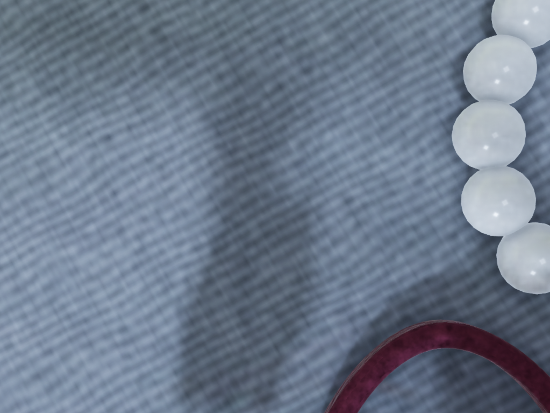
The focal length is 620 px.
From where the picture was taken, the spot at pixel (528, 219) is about 9.4 cm away.
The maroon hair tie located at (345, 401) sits 9.4 cm from the camera.
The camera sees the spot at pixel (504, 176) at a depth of 9.3 cm.
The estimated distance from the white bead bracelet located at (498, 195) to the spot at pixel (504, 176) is 0.3 cm.
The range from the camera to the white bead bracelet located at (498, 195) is 9.2 cm.
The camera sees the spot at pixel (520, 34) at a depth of 9.6 cm.
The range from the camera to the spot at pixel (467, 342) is 9.4 cm.
